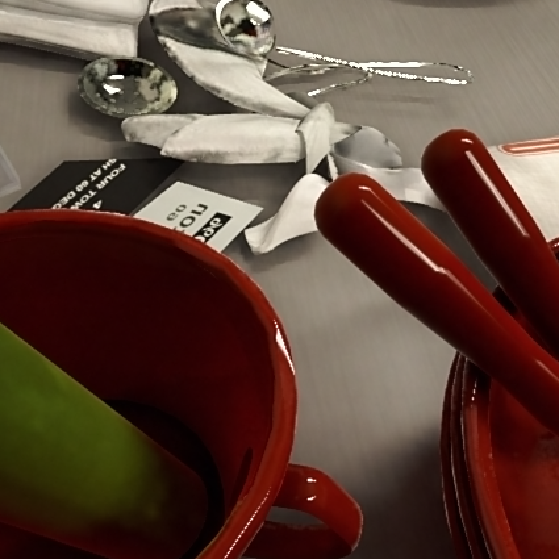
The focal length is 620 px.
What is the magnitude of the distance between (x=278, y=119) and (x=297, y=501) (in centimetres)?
18.1

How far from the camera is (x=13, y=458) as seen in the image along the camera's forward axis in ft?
0.391

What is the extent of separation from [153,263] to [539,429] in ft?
0.441

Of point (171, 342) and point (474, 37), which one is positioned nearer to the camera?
point (171, 342)

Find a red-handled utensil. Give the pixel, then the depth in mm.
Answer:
[534, 275], 144 mm

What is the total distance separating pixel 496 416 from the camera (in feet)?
0.595

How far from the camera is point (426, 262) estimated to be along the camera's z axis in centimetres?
12.8

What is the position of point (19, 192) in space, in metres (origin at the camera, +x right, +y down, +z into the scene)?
(-0.098, -0.034, 0.252)

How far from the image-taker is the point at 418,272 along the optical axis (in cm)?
12.8

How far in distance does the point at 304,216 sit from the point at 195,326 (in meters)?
0.099

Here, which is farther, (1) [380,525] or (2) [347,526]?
(1) [380,525]

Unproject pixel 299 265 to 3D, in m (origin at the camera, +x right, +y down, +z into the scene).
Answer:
(0.009, -0.006, 0.248)

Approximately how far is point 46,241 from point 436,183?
0.091 meters

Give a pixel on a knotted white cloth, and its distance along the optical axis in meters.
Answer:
[313,129], 0.260 meters

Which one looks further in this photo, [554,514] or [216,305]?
[554,514]

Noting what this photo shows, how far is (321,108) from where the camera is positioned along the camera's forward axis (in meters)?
0.264

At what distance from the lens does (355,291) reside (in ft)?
0.800

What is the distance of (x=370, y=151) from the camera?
10.85 inches

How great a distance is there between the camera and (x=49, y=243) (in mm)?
146
